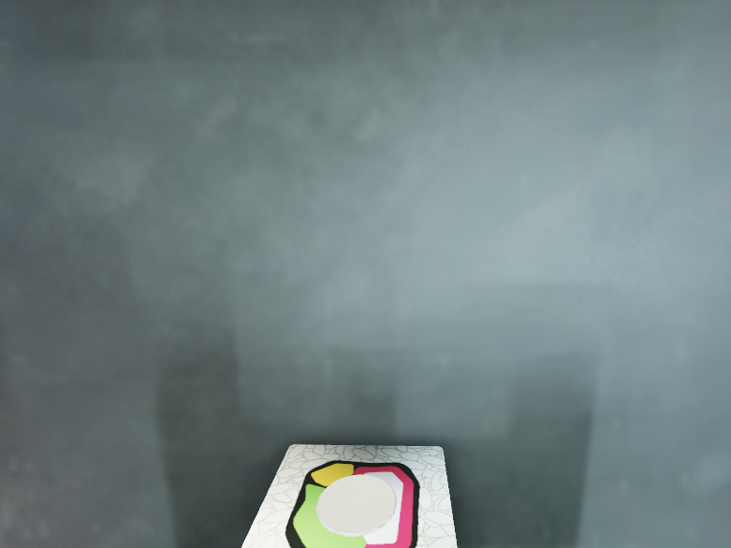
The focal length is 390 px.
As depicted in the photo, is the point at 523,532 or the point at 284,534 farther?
the point at 523,532

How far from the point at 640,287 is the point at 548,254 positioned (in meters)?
0.023

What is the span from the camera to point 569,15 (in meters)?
0.074

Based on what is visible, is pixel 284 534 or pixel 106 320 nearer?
pixel 284 534

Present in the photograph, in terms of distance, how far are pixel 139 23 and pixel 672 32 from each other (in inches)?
4.12

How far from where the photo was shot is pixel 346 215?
3.38 inches

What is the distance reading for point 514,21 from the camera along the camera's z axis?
7.5cm

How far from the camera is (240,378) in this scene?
9.6 cm

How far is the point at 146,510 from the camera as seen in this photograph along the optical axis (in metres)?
0.106

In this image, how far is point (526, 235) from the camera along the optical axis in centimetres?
8.2

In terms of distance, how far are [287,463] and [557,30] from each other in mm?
108

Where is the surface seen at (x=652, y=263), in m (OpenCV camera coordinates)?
(0.064, -0.002, 0.080)

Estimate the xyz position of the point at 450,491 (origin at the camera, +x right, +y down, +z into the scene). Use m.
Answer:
(0.022, 0.056, 0.096)

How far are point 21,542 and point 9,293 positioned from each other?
0.227 ft

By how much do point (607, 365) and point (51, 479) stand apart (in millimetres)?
141

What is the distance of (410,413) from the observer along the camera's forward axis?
9.3 cm

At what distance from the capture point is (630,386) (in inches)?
3.37

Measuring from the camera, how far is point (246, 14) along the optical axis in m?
0.081

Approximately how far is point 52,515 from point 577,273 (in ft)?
0.477

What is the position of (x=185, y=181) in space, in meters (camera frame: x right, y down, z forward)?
(-0.037, -0.019, 0.088)

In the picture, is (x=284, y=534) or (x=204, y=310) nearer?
(x=284, y=534)
